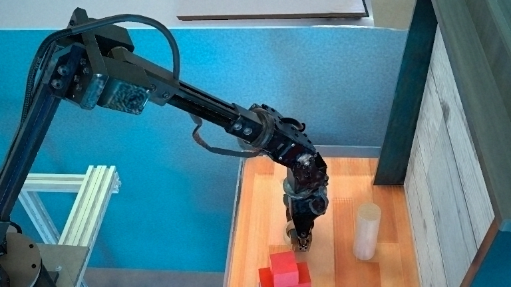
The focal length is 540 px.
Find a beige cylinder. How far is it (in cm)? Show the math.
Position in the image: (369, 215)
Opposite edges: (355, 229), (377, 232)
Span in pixels = sqrt((377 - 355)^2 + (232 - 229)^2) = 22 px
Physical span: about 2.9 cm
Depth = focal length * physical span / span in pixels = 540 * 2.9 / 22 = 71.2 cm
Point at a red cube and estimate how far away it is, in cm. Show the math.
Position in the image: (283, 264)
Opposite edges: (270, 271), (297, 267)
Span in pixels = sqrt((297 - 270)^2 + (271 - 267)^2) = 27 px
Physical span: about 3.1 cm
Depth = focal length * physical span / span in pixels = 540 * 3.1 / 27 = 62.0 cm
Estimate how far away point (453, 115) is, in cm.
54.8
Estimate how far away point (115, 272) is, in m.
1.364
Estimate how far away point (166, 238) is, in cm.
125.7
